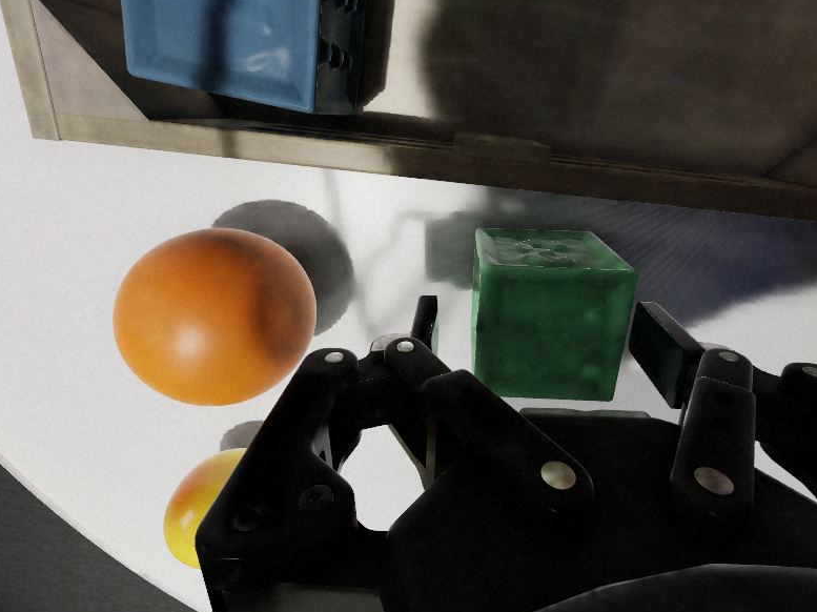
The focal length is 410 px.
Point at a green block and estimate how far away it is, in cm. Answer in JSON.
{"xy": [564, 344], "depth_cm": 15.4}
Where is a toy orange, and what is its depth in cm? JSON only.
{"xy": [229, 342], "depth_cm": 14.1}
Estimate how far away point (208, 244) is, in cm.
14.9
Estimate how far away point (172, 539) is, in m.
0.191
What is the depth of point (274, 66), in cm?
12.3
